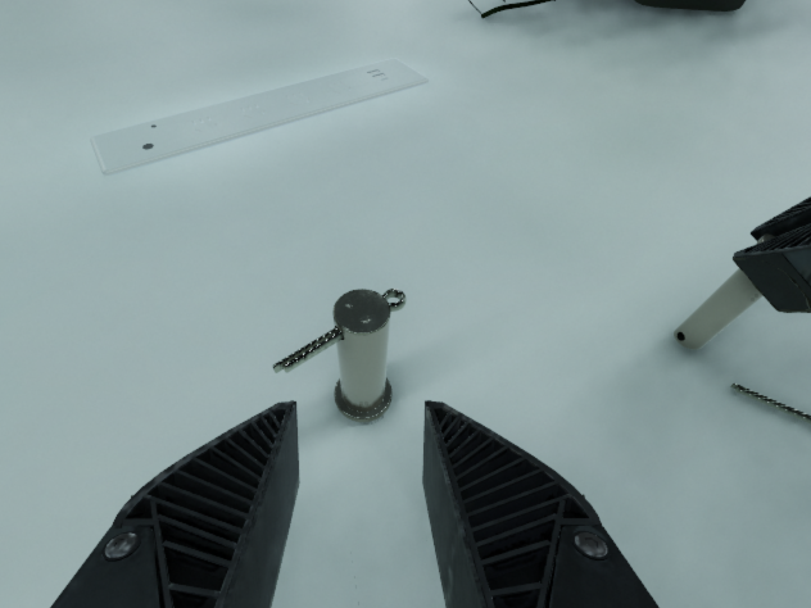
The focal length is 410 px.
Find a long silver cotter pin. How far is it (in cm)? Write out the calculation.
Position in the image: (320, 345)
Edge pixels: (274, 372), (341, 332)
Size in the image = √((341 − 274)² + (372 − 332)²) = 78 px
Physical size ≈ 2.5 cm
Depth = focal length × physical size / size in the image = 410 × 2.5 / 78 = 13.1 cm
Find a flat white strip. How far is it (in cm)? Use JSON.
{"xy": [132, 149], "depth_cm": 31.1}
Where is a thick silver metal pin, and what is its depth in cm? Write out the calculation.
Position in the image: (365, 353)
Edge pixels: (337, 355), (387, 354)
Size in the image = √((387 − 337)² + (355 − 354)²) = 50 px
Physical size ≈ 1.8 cm
Depth = focal length × physical size / size in the image = 410 × 1.8 / 50 = 14.8 cm
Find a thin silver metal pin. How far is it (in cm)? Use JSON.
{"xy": [720, 305], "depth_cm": 18.1}
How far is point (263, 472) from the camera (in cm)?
8.1
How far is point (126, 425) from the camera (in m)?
0.181
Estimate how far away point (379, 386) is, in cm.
16.7
